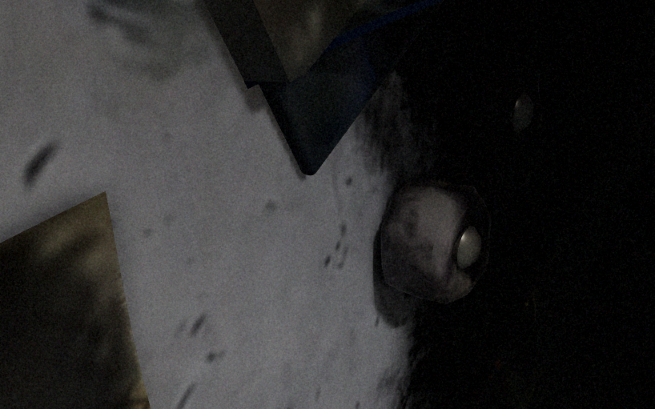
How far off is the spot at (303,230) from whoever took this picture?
About 3 inches from the camera.

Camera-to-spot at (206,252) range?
3 inches.

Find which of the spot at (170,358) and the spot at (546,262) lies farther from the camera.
The spot at (546,262) is further.

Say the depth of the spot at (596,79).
Roughly 6 inches.

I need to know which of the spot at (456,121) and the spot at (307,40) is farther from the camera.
The spot at (456,121) is the more distant one.

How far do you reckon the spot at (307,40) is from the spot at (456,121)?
2 inches

